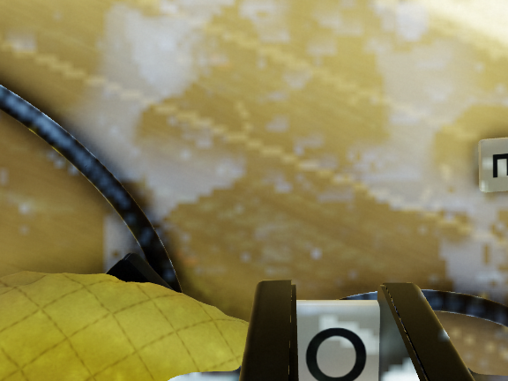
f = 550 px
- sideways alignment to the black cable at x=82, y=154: Left 8 cm.
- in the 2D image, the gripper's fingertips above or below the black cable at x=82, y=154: Below.
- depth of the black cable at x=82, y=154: 19 cm.
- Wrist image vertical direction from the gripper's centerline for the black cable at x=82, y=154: Up.
